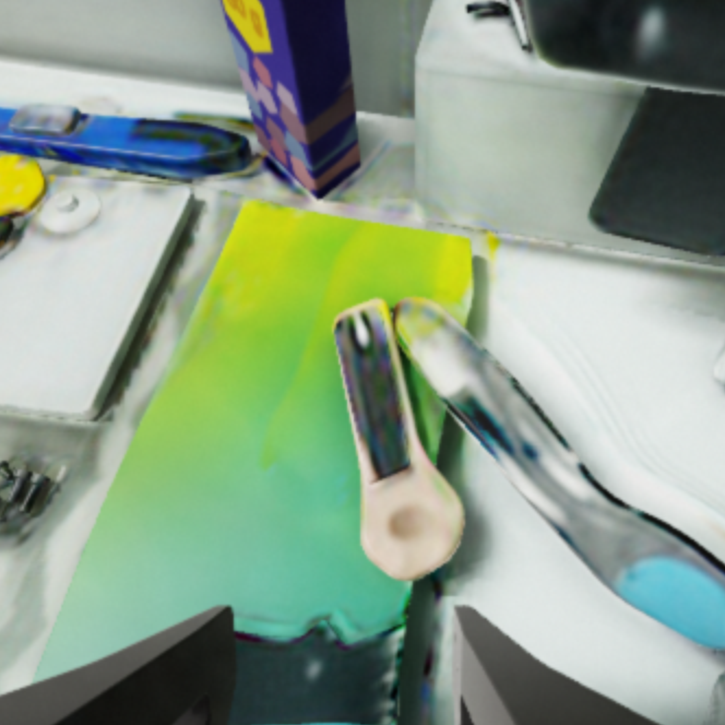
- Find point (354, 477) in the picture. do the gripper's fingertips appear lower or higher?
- lower
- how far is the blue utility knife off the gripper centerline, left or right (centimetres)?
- left by 9.2 centimeters
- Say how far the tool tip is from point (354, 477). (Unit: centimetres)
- 5.5 centimeters
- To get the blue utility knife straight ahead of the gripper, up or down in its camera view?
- up
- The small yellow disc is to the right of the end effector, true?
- nope
